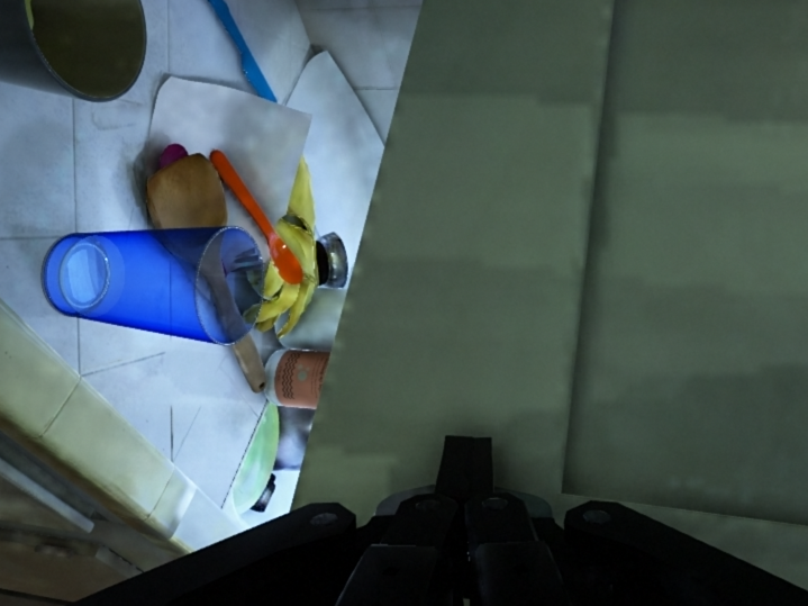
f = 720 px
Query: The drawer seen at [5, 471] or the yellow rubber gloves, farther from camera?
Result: The yellow rubber gloves, I'd say.
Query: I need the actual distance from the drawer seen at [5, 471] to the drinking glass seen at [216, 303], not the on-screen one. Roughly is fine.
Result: I'd say 0.26 m.
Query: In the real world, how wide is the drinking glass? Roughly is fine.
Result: 0.07 m wide.
